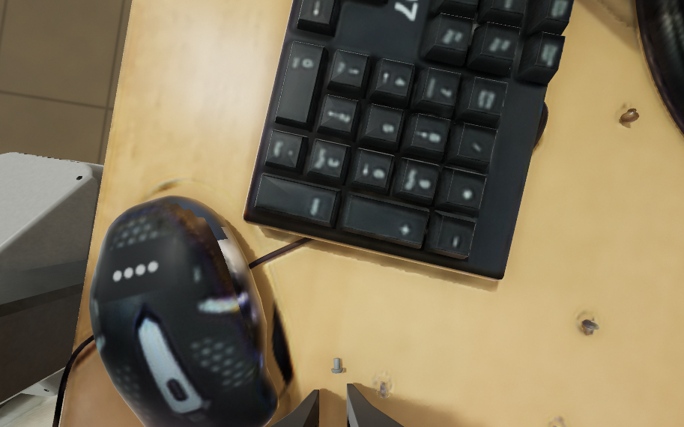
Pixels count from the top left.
Query: Depth reading at the black mouse cord at x=60, y=401?
A) 0.12 m
B) 0.07 m
Result: A)
Query: Depth reading at the black keyboard at x=377, y=169?
A) 0.11 m
B) 0.05 m
Result: A)
Query: Depth reading at the surface at x=440, y=51?
A) 0.11 m
B) 0.07 m
C) 0.17 m
Result: A)
Query: Depth reading at the surface at x=248, y=288?
A) 0.24 m
B) 0.53 m
C) 0.11 m
Result: C)
Query: Depth reading at the surface at x=371, y=416?
A) 0.25 m
B) 0.08 m
C) 0.12 m
D) 0.17 m
Result: B)
Query: Depth reading at the surface at x=382, y=420?
A) 0.08 m
B) 0.16 m
Result: A)
